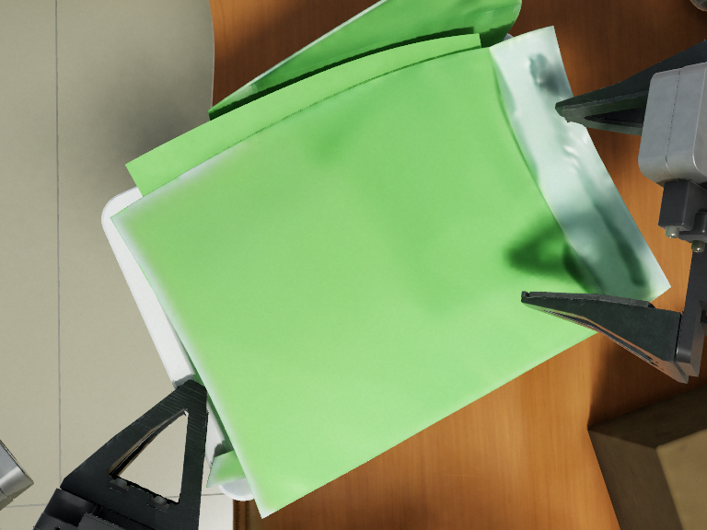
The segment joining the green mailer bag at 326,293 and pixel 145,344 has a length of 92.0 centimeters.
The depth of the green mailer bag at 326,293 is 43.0 centimeters.
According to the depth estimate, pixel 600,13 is 60.3 centimeters from the camera.
